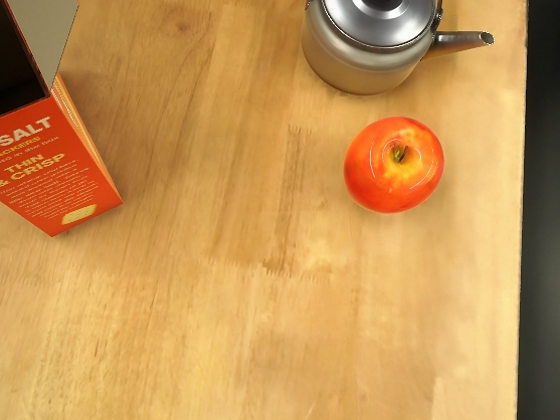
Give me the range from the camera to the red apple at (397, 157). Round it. 16 inches.
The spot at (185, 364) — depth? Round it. 16 inches.
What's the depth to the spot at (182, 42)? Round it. 19 inches.
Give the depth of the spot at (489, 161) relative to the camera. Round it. 19 inches.
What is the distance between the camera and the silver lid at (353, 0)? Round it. 17 inches.
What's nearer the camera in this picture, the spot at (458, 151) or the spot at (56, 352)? The spot at (56, 352).
